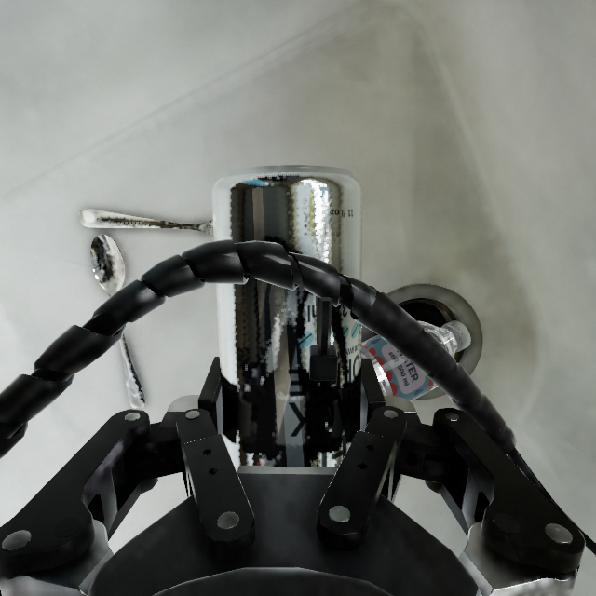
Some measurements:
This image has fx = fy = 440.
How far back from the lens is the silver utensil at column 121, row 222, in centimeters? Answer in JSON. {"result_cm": 39.1}
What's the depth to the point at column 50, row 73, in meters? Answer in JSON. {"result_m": 0.242}
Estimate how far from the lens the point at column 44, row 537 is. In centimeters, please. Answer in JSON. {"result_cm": 10.1}
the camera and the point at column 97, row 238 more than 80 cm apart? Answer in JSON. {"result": false}
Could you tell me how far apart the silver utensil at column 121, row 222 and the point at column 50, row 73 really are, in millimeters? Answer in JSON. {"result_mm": 160}
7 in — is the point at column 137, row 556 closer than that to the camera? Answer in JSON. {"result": true}
